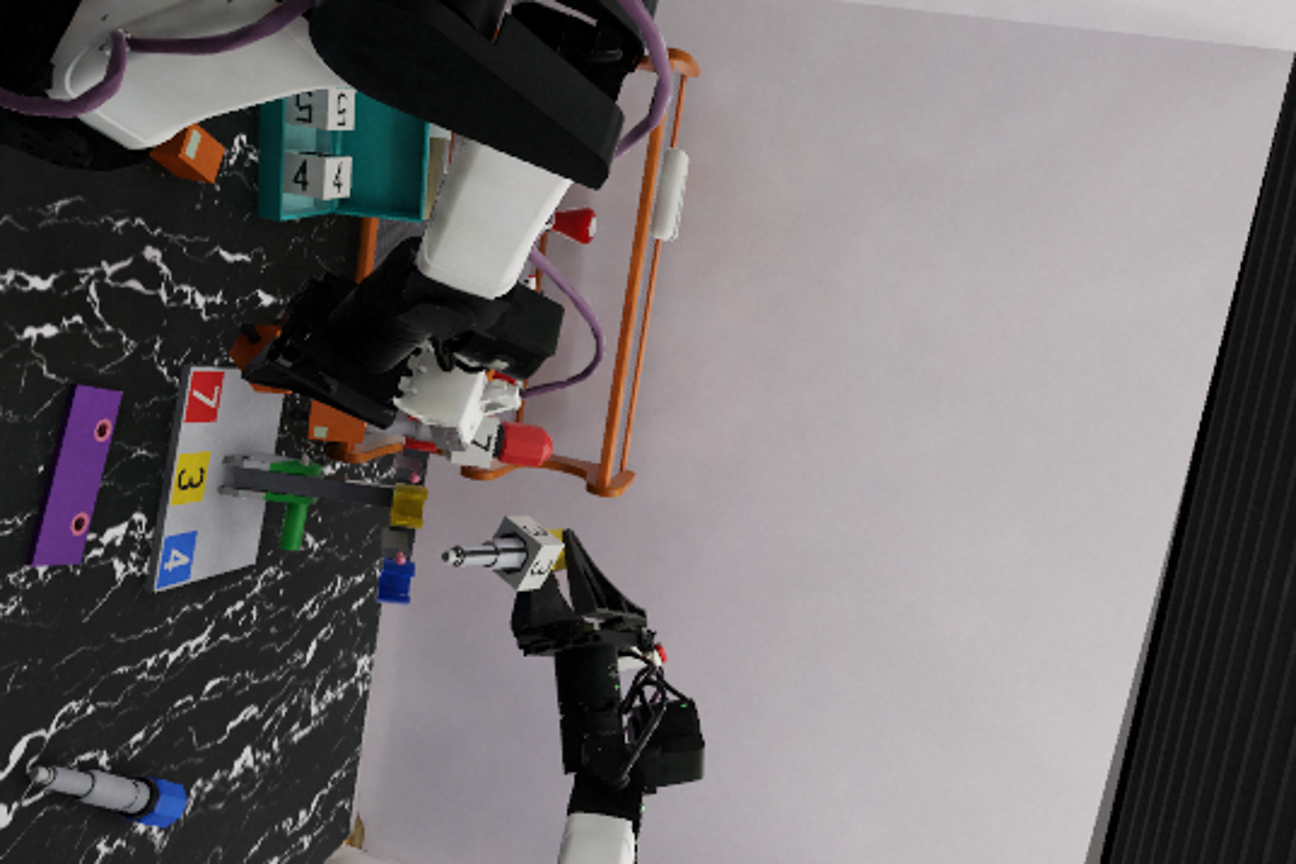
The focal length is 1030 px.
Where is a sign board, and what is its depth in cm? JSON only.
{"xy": [95, 409], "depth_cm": 74.6}
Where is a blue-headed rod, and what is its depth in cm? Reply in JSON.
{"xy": [109, 790], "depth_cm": 81.4}
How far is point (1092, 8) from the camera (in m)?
1.107
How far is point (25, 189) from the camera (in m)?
0.656
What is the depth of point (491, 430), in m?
0.924
